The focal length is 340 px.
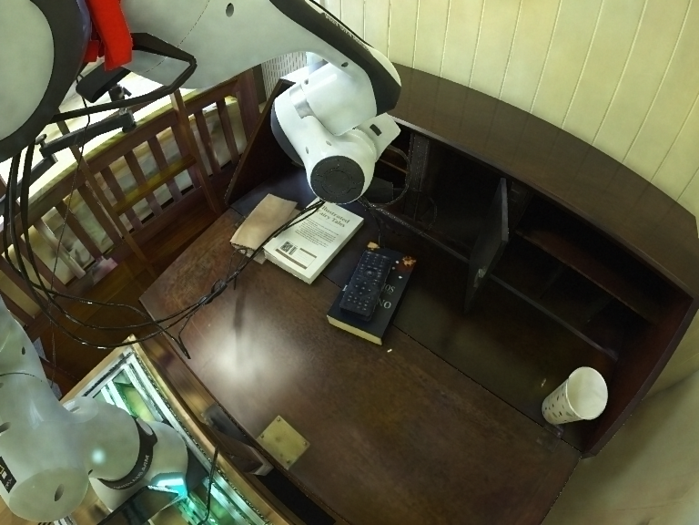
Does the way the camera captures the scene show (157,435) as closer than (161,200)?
Yes

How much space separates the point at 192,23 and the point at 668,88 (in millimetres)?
788

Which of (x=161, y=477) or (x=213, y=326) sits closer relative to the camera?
(x=161, y=477)

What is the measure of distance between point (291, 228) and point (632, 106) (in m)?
0.80

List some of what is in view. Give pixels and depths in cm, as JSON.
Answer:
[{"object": "white patterned paper cup", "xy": [574, 406], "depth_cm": 48.0}, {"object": "remote control", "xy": [361, 283], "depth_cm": 61.3}, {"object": "compartment door", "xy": [496, 219], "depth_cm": 51.4}]

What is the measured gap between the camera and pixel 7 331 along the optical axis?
0.17m

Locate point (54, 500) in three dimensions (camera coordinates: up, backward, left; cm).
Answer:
(-19.9, -15.1, 24.6)

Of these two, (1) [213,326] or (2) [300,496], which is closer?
(1) [213,326]

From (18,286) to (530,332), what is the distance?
5.071 ft

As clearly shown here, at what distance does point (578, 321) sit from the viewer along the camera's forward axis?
1.983 ft

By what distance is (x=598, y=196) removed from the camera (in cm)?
47.4

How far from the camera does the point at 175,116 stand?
101.4 centimetres

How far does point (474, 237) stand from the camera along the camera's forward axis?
2.420 feet

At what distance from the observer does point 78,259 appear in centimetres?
99.6

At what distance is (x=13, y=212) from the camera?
6.34 inches

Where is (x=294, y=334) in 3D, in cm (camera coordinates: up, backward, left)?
(-13.7, -63.2, 10.6)

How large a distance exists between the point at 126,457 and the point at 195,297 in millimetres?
412

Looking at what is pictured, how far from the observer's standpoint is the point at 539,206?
0.62 meters
